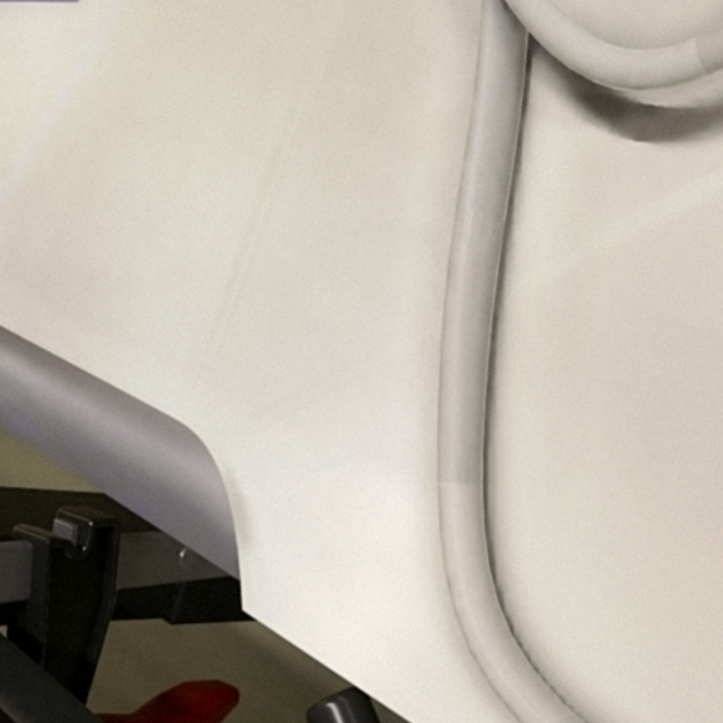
(1) Would you say the light grey cable located at 477,245 sits under 10 cm away from the camera? (Y/N)
Solution: N
(2) The surface at 628,104 is how far from the camera? Give it in cm. Digits only.
Solution: 23.1
(3) Camera-to-surface at 279,91 range? Give it in cm. Digits only.
Solution: 29.8
(4) The surface at 670,277 is how far from the camera? Give it in cm. Digits only.
Solution: 22.0
(5) the surface at 232,528 or the surface at 497,163 nearer to camera
Solution: surface at 497,163
